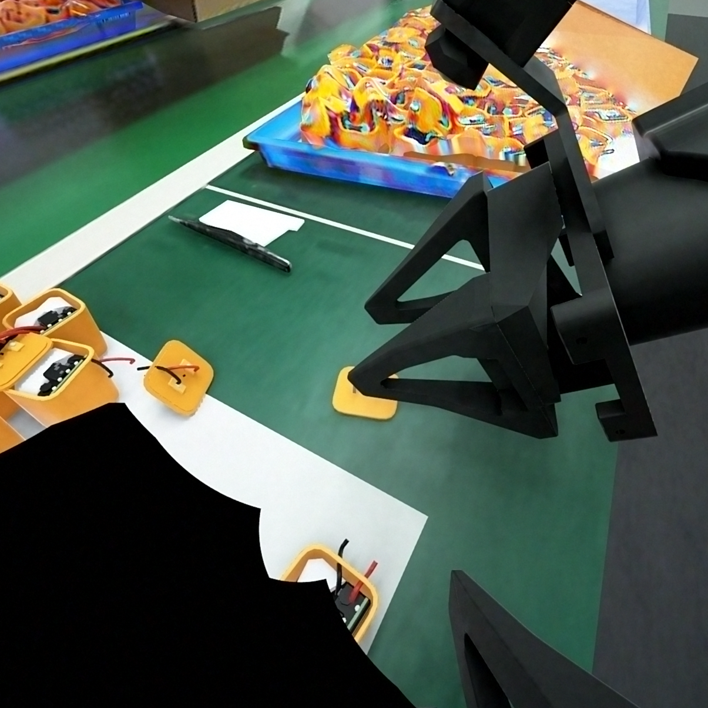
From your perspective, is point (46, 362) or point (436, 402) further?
point (46, 362)

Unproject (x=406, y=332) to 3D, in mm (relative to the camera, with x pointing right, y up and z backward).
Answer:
(19, 8, -152)

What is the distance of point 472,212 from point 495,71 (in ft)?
1.202

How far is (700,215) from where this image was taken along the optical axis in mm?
112

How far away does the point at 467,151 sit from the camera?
348mm

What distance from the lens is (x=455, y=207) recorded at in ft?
0.564

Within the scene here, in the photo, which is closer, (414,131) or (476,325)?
(476,325)

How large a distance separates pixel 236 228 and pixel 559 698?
0.329m

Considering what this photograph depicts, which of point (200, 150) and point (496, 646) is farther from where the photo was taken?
point (200, 150)

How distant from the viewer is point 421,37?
49.9 centimetres

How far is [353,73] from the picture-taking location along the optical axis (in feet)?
1.409

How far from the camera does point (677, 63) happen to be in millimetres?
472

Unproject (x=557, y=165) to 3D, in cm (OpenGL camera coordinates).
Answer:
(6.9, 6.4, -14.5)

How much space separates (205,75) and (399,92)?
369mm

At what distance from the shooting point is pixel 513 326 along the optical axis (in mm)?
118

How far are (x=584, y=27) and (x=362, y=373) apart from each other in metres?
0.667

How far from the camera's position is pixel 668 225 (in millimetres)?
116
